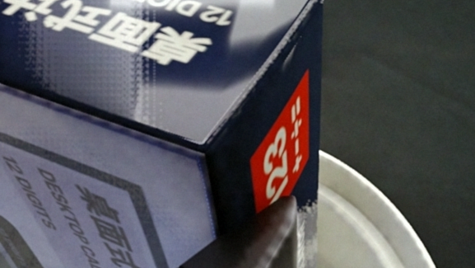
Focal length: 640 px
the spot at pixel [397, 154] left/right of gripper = right
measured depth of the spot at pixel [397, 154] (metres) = 0.315
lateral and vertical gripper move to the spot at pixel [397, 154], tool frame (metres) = right by 0.024, down by 0.067
